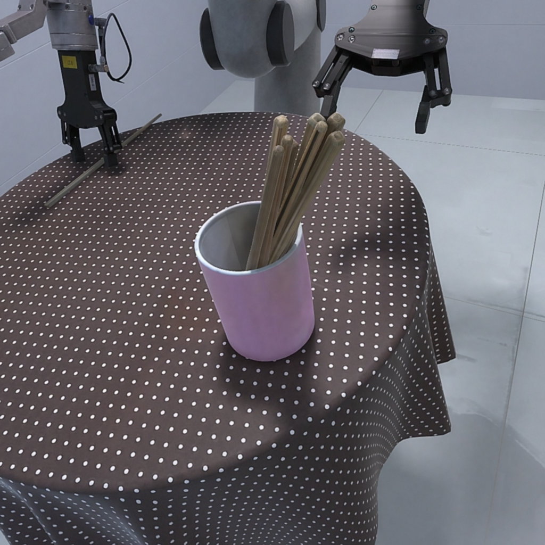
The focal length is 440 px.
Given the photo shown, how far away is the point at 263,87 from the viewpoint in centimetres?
104.7

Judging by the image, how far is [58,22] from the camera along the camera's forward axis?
0.544m

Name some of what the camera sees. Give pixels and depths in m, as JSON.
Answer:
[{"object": "greyish wooden chopstick", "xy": [98, 165], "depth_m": 0.656}, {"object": "pink cup", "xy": [277, 329], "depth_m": 0.352}, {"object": "tan wooden chopstick", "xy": [303, 172], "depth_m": 0.206}]

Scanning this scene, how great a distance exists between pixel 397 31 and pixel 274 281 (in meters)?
0.226

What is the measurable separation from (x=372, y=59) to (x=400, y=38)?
26 millimetres

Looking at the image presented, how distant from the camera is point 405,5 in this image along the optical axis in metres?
0.354

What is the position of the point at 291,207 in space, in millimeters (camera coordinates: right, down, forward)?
(11, -37, 252)

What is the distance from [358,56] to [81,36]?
1.238ft

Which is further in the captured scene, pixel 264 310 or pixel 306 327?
pixel 306 327

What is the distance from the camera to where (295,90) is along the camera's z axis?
1028 mm

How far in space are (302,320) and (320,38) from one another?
0.918m

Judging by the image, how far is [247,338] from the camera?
1.184ft

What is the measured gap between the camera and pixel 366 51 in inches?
14.11

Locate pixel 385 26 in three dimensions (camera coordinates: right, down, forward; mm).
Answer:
(92, -200, 356)

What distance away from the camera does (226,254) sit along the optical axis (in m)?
0.383

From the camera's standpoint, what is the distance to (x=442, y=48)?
1.113 ft

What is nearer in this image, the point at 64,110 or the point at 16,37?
the point at 16,37

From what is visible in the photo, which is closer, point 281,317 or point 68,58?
point 281,317
